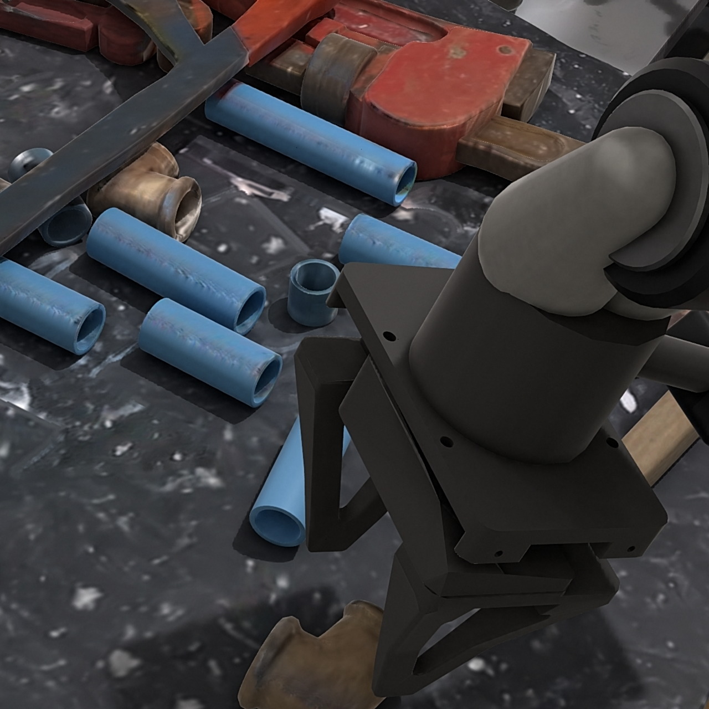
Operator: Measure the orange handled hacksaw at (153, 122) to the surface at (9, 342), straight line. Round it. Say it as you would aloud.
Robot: Four inches.
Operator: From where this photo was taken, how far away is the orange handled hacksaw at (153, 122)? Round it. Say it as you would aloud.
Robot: Twenty-eight inches.
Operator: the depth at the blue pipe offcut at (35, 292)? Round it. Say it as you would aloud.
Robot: Twenty-six inches.
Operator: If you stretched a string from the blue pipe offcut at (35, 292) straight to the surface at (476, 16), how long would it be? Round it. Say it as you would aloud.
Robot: Eleven inches.
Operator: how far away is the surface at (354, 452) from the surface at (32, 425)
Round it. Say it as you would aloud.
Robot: Five inches.
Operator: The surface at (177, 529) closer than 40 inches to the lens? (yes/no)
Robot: Yes.
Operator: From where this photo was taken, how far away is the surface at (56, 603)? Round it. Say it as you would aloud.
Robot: Twenty-four inches.
